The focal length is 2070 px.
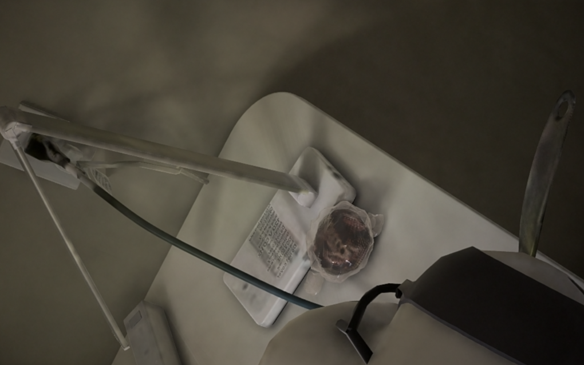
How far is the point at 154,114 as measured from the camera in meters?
2.326

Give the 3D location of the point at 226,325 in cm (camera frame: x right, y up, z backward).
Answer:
(-7.2, -15.7, -227.1)

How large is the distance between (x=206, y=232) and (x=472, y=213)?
41.7 cm

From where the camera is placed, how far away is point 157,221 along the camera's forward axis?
7.806ft

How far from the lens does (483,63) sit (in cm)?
254.1

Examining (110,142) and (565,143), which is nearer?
(110,142)

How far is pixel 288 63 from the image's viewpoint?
94.26 inches

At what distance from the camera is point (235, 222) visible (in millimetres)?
2318

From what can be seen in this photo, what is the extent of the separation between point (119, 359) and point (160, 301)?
0.086 m

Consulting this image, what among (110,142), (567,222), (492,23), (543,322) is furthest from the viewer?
(567,222)

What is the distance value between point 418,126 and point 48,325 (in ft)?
1.700

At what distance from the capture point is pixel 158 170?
2305 millimetres

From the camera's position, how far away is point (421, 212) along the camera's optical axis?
2.095m

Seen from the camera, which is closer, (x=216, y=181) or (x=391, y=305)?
(x=391, y=305)

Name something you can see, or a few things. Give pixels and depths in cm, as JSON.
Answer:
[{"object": "dark cable", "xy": [256, 281], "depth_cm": 211.8}, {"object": "clear bag", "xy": [342, 225], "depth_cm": 211.9}]

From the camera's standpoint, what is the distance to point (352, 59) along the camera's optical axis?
2.439 metres

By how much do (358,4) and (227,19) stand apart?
0.174 m

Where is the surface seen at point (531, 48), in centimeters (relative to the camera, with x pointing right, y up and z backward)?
(29.7, 16.7, -257.1)
